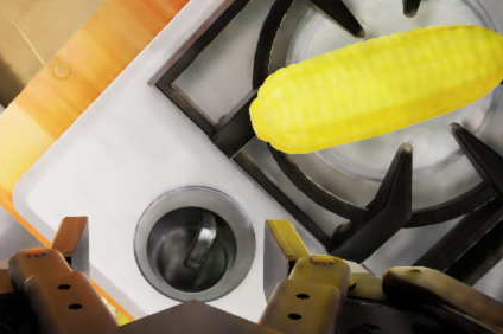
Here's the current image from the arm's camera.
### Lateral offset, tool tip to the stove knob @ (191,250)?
Right 0.7 centimetres

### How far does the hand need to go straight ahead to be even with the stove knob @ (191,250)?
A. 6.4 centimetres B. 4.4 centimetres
A

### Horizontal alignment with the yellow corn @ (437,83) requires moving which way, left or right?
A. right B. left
A

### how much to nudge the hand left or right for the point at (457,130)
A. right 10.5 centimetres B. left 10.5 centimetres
A

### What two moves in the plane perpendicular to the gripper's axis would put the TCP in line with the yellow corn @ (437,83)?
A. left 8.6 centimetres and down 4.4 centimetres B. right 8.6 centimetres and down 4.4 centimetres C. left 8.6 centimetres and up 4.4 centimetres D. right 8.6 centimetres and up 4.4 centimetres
D

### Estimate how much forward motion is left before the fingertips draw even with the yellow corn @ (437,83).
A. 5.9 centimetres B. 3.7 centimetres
B

